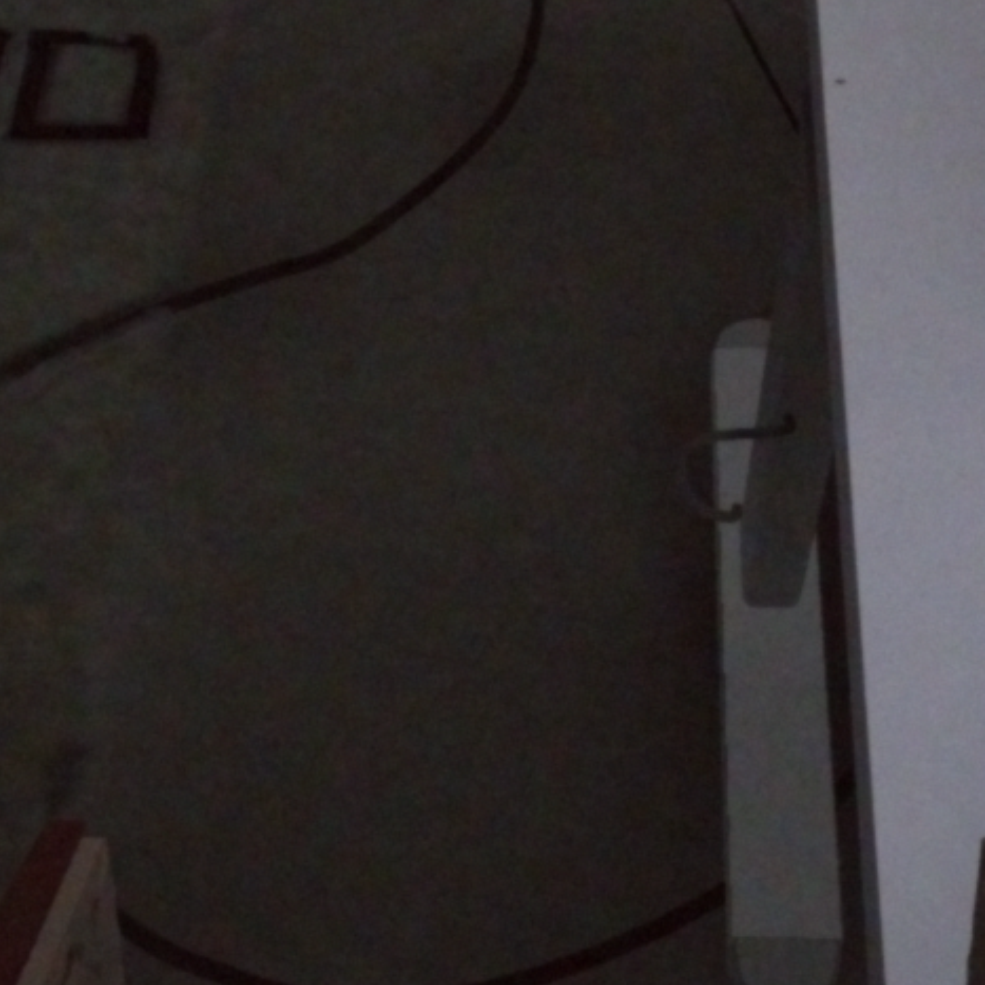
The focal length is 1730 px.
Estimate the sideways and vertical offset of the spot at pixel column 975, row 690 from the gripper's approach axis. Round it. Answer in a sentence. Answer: To center the spot at pixel column 975, row 690 on the tool axis, the gripper moves 9 cm to the right and 9 cm down.
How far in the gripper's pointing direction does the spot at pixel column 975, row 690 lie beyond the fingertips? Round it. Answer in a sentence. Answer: Measured along the approach axis, the fingertips are short of the spot at pixel column 975, row 690 by 19 cm.
